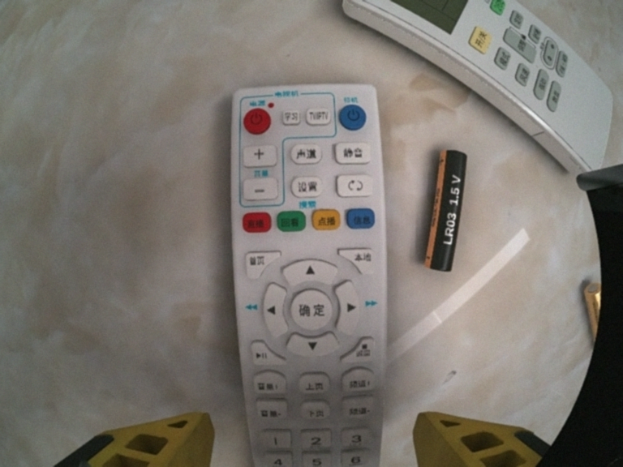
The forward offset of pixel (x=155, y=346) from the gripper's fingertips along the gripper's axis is 1 inch.
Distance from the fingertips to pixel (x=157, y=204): 4 inches.
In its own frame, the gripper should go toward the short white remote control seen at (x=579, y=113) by 4 inches right and 4 inches up.
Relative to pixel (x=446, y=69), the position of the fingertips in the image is lower.
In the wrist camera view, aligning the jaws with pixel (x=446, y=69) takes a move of 2 inches right and 5 inches up.
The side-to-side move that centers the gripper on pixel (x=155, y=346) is 3 inches left.
